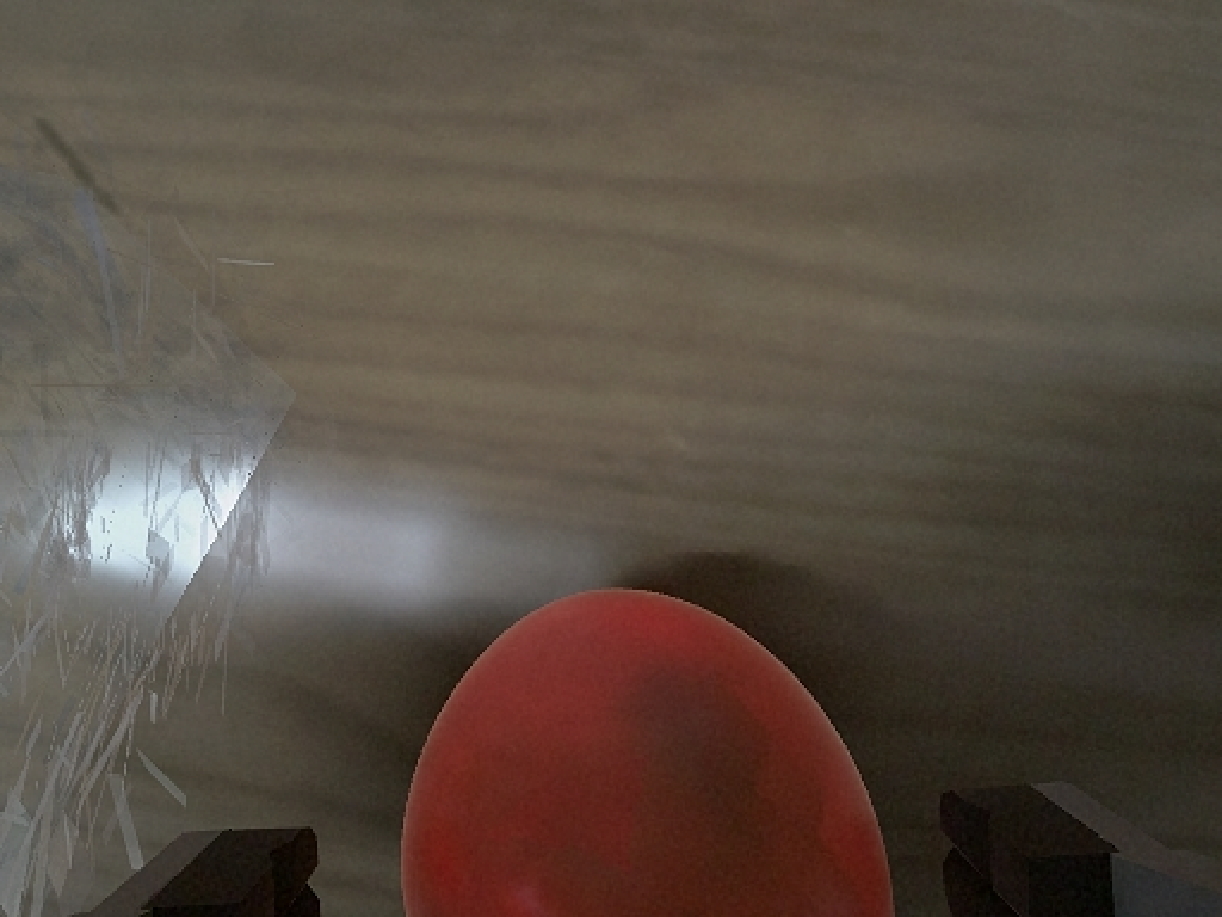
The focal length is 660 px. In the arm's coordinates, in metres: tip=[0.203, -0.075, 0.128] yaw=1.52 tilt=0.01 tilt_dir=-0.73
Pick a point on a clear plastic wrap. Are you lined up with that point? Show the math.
Clear plastic wrap: pixel (94, 607)
Where the gripper would land: (625, 755)
Gap right in the image ~ -0.089 m
Gap up in the image ~ 0.030 m
Image right, in the arm's axes = (cos(yaw), sin(yaw)) = (cos(1.52), sin(1.52)) = (0.051, 0.999)
Image up, in the arm's axes = (-sin(yaw), cos(yaw)) = (-0.999, 0.051)
Move = gap right * image right + gap up * image up = -0.089 * (0.051, 0.999) + 0.030 * (-0.999, 0.051) = (-0.035, -0.087) m
New position = tip + move = (0.203, -0.075) + (-0.035, -0.087) = (0.168, -0.162) m
Length of the move = sqrt((-0.035)**2 + (-0.087)**2) = 0.094 m
Lined up (within 0.02 m)? 0.094 >= 0.02, so no
